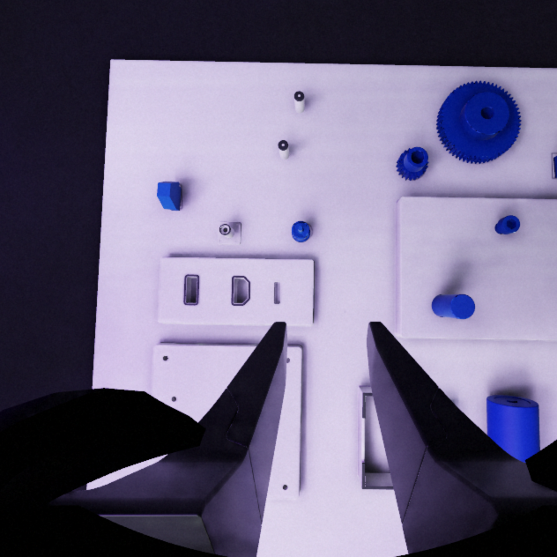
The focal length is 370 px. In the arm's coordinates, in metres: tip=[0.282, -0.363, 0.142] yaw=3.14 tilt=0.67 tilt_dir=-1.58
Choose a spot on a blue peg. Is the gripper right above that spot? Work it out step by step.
Blue peg: at (461, 306)
Where the gripper would land: (317, 314)
Offset right in the image: about 0.091 m
Offset up in the image: about 0.007 m
Image right, in the arm's axes = (cos(yaw), sin(yaw)) = (cos(3.14), sin(3.14)) = (-1.000, 0.002)
Image up, in the arm's axes = (-sin(yaw), cos(yaw)) = (-0.002, -1.000)
Move = offset right * image right + offset up * image up = 0.091 * (-1.000, 0.002) + 0.007 * (-0.002, -1.000) = (-0.091, -0.007) m
Goal = tip + move = (0.282, -0.363) + (-0.091, -0.007) = (0.191, -0.370) m
Length of the move = sqrt((-0.091)^2 + (-0.007)^2) = 0.091 m
Lined up (within 0.02 m)? 0.091 >= 0.02, so no
